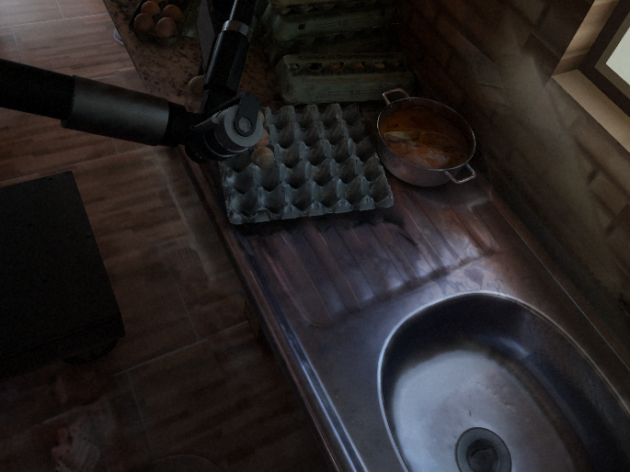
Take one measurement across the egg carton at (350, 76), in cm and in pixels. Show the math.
Actual span: about 29.3 cm
Edges: (276, 81), (412, 73)
Apparent span = sqrt((412 - 276)^2 + (81 - 73)^2) = 136 px
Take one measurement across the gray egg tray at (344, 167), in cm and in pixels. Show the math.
Actual span: about 30.7 cm
Edges: (219, 169), (376, 151)
Apparent span = sqrt((376 - 219)^2 + (169 - 151)^2) = 158 px
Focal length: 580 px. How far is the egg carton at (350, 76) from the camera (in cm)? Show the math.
Depth = focal length * actual span / apparent span = 580 * 29.3 / 136 = 125.0 cm
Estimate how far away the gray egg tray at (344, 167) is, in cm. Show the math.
Depth = focal length * actual span / apparent span = 580 * 30.7 / 158 = 112.7 cm
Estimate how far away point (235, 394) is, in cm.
176.6
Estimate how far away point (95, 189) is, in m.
2.158
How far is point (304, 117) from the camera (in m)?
1.176
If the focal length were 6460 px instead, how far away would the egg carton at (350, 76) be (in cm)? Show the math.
Depth = focal length * actual span / apparent span = 6460 * 29.3 / 136 = 1391.8 cm
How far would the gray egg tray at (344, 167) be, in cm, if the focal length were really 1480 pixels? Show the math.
Depth = focal length * actual span / apparent span = 1480 * 30.7 / 158 = 287.6 cm
